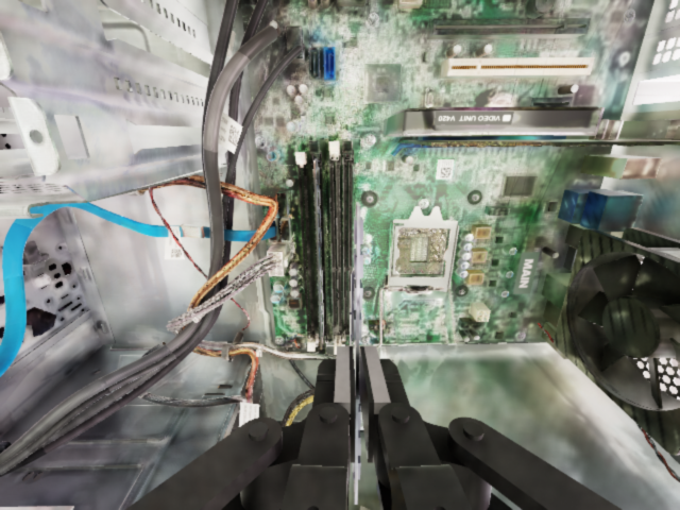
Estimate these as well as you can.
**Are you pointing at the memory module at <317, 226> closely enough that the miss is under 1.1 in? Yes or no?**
No

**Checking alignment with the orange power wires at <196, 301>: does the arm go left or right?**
left

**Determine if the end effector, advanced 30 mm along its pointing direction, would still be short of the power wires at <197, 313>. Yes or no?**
Yes

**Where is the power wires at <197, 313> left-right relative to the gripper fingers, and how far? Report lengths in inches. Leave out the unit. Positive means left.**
3.7

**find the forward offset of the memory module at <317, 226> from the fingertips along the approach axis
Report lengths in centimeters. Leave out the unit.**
8.3

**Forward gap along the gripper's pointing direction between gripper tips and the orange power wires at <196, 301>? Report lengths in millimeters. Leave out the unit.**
68

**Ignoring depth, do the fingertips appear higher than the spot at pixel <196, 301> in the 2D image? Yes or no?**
No

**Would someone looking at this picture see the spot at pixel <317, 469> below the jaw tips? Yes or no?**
Yes

